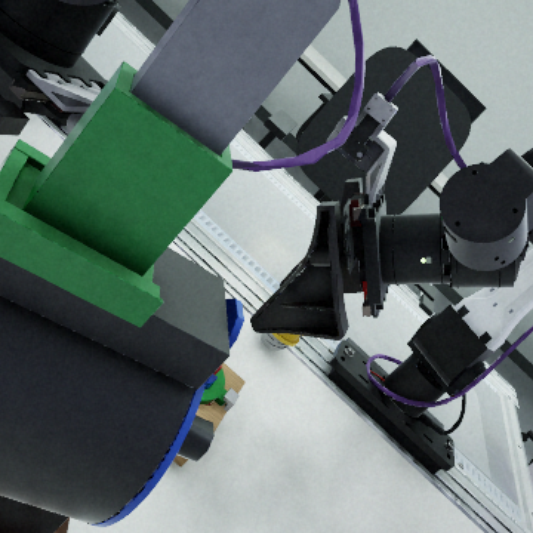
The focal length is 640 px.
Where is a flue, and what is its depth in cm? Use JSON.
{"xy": [205, 43], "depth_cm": 21.3}
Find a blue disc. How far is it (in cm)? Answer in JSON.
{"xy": [190, 447], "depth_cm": 31.0}
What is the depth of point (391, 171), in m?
2.269
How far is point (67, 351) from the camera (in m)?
0.240
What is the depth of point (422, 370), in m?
0.768
